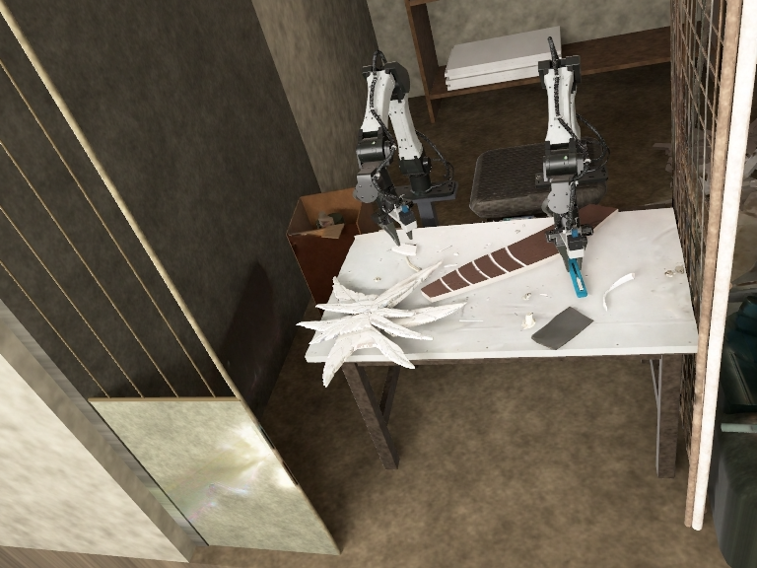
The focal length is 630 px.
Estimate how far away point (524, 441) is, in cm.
179.8
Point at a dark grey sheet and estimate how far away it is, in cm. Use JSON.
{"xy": [575, 320], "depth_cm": 136.1}
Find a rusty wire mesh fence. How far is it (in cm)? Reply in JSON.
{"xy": [683, 96], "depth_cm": 127.2}
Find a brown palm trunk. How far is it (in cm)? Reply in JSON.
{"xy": [543, 251], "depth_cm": 154.7}
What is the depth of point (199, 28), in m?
1.923
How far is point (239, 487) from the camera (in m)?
1.537
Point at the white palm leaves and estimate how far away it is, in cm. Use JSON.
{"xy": [368, 319], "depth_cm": 147.0}
